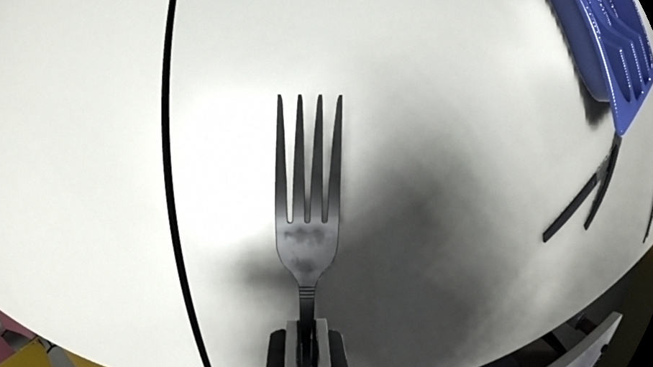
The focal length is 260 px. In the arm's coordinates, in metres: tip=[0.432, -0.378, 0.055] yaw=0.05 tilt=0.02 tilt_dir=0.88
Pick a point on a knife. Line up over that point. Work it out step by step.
Knife: at (587, 190)
Where the gripper would land: (303, 289)
Gap right in the picture ≈ 0.281 m
Gap up in the picture ≈ 0.055 m
Picture right, in the arm's axes = (cos(yaw), sin(yaw)) = (cos(0.05), sin(0.05)) = (0.999, 0.050)
Picture up, in the arm's axes = (-sin(yaw), cos(yaw)) = (-0.050, 0.999)
Move = gap right · picture right + gap up · picture up = 0.281 · (0.999, 0.050) + 0.055 · (-0.050, 0.999) = (0.278, 0.069) m
Goal = tip + move = (0.432, -0.378) + (0.278, 0.069) = (0.710, -0.309) m
Distance to move = √(0.278² + 0.069²) = 0.286 m
Lined up to begin with (within 0.02 m)? 0.286 ≥ 0.02, so no
